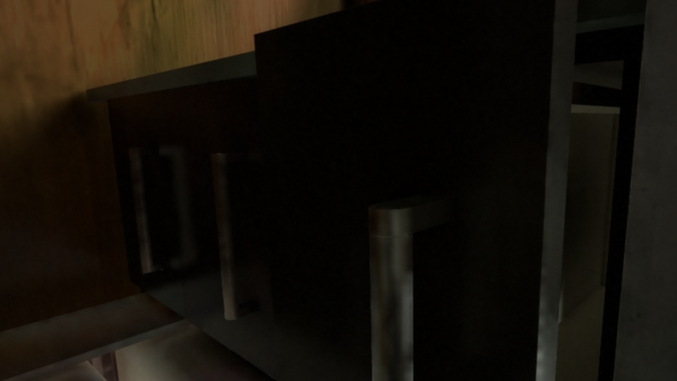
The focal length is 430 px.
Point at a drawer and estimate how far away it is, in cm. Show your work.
Pixel: (146, 190)
Edge pixels: (134, 94), (156, 298)
Size in pixels = sqrt((156 - 134)^2 + (298 - 94)^2) = 205 px
Real size: about 31.0 cm
Distance from the camera = focal length * real size / size in pixels = 430 * 31.0 / 205 = 65.0 cm
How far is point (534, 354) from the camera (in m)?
0.139
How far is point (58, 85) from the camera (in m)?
0.739
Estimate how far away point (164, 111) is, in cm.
55.5
